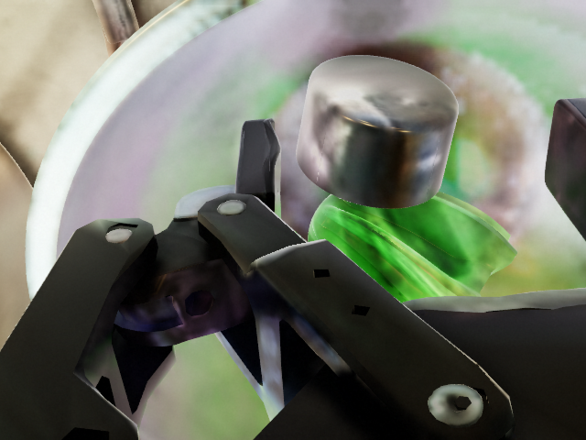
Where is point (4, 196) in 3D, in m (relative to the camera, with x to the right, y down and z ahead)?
(-0.093, -0.008, 0.228)

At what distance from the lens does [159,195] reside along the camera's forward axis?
0.219m

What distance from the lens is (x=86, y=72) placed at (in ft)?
0.743

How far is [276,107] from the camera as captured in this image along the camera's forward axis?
8.91 inches

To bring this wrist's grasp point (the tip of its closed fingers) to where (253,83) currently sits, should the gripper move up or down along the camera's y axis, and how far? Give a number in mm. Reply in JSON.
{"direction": "up", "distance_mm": 21}

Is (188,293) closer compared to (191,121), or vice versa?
(188,293)

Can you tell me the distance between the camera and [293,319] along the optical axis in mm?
93

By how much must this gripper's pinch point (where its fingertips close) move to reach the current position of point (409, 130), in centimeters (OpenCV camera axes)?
(0.3, -0.3, 1.3)

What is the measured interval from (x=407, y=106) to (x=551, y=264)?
92 millimetres

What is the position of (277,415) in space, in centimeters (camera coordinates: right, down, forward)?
(-0.2, 2.2, 8.2)

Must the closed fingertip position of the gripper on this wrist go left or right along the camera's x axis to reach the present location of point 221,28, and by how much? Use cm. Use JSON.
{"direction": "left", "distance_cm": 4.5}

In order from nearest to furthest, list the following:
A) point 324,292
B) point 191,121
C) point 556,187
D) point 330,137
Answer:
1. point 324,292
2. point 556,187
3. point 330,137
4. point 191,121

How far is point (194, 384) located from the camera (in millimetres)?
238

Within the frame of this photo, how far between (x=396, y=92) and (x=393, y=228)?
0.150 feet

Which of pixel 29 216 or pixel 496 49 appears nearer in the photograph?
pixel 29 216

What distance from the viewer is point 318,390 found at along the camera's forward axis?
86 millimetres

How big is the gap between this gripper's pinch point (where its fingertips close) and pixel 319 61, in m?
0.057

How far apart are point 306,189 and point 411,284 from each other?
52mm

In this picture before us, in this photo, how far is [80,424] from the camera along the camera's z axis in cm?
8.0

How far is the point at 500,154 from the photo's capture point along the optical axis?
0.232 metres

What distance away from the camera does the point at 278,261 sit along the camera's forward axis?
0.098 metres

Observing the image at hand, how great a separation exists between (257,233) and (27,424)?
46 mm

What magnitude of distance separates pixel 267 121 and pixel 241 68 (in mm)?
54

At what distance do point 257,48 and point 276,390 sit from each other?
0.117 meters

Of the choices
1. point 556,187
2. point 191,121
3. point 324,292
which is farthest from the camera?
point 191,121

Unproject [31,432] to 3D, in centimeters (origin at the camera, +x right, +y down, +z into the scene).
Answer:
(-2.9, 2.4, 7.9)

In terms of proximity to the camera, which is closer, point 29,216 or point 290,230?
point 290,230
